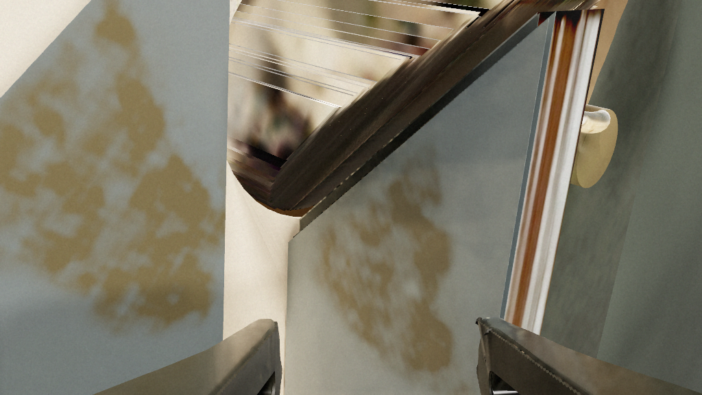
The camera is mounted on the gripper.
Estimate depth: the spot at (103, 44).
The spot at (103, 44) sits about 17 centimeters away.
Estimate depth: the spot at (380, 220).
The spot at (380, 220) sits about 21 centimeters away.
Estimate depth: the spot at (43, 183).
The spot at (43, 183) sits about 17 centimeters away.
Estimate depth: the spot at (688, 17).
The spot at (688, 17) sits about 181 centimeters away.
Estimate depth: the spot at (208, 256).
The spot at (208, 256) sits about 22 centimeters away.
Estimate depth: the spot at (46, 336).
The spot at (46, 336) sits about 19 centimeters away.
